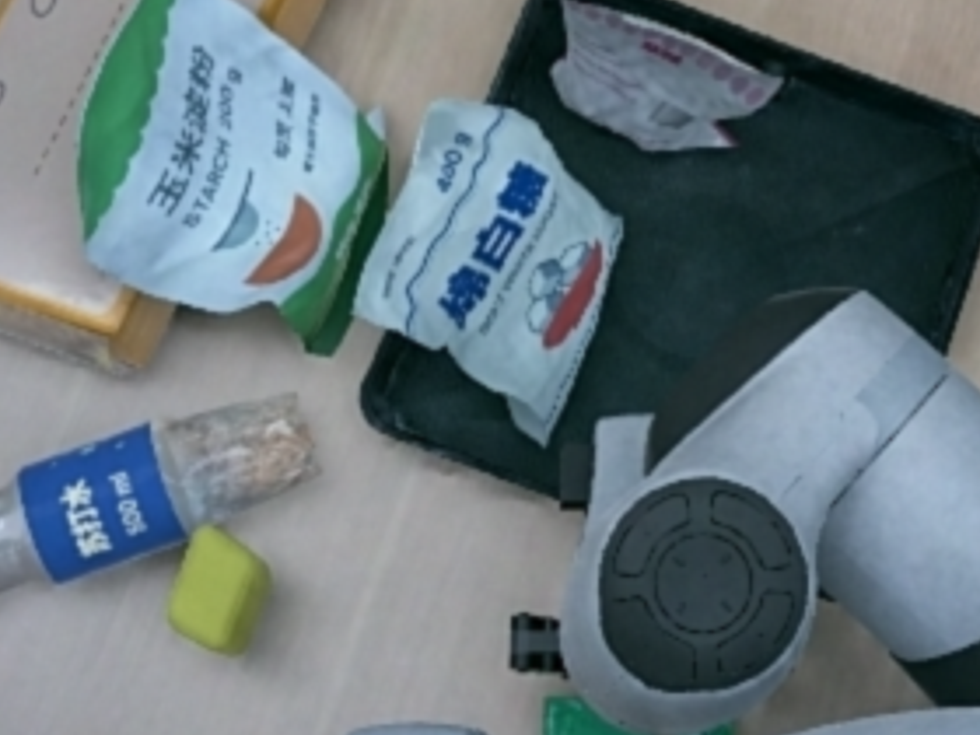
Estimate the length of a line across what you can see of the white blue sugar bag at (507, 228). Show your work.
True span ≈ 11.5 cm
Endpoints: (455, 358), (544, 136)
Span in the image = sqrt((544 - 455)^2 + (358 - 136)^2) = 239 px
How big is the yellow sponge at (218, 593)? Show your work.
True span ≈ 4.9 cm
Endpoints: (199, 643), (239, 543)
Span in the image = sqrt((239 - 199)^2 + (643 - 543)^2) = 108 px
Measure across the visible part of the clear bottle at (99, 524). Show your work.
True span ≈ 6.0 cm
Endpoints: (74, 448), (114, 566)
Span in the image = sqrt((114 - 74)^2 + (566 - 448)^2) = 125 px
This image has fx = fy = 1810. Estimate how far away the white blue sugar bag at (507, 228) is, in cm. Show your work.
Depth = focal length * true span / span in the image = 1810 * 11.5 / 239 = 87.1 cm
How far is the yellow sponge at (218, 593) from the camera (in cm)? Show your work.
Depth = focal length * true span / span in the image = 1810 * 4.9 / 108 = 82.1 cm
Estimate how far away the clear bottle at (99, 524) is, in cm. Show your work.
Depth = focal length * true span / span in the image = 1810 * 6.0 / 125 = 86.9 cm
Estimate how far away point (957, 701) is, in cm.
64.7
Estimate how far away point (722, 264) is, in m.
0.987
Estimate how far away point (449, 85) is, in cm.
100.3
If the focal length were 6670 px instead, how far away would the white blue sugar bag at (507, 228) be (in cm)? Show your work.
Depth = focal length * true span / span in the image = 6670 * 11.5 / 239 = 320.9 cm
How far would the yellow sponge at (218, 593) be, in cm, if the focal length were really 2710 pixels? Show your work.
Depth = focal length * true span / span in the image = 2710 * 4.9 / 108 = 123.0 cm
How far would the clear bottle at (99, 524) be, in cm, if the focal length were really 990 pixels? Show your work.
Depth = focal length * true span / span in the image = 990 * 6.0 / 125 = 47.5 cm
